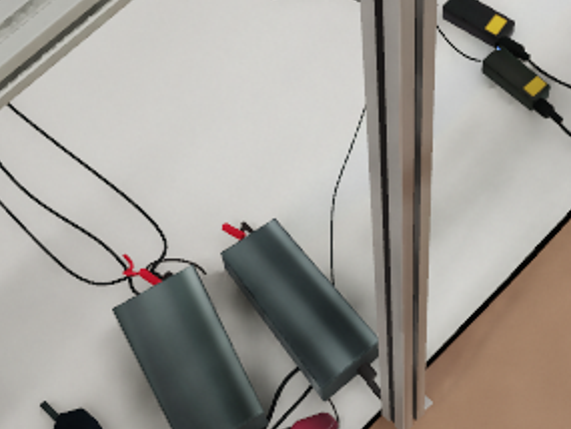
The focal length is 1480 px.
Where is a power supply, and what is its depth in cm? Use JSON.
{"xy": [301, 327], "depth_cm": 189.2}
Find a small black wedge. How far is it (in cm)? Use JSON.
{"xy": [67, 427], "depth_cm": 187.8}
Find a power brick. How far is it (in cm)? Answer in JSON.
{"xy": [527, 87], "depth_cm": 207.4}
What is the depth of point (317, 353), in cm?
187.7
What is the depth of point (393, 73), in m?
1.08
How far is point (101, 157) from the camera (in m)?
2.05
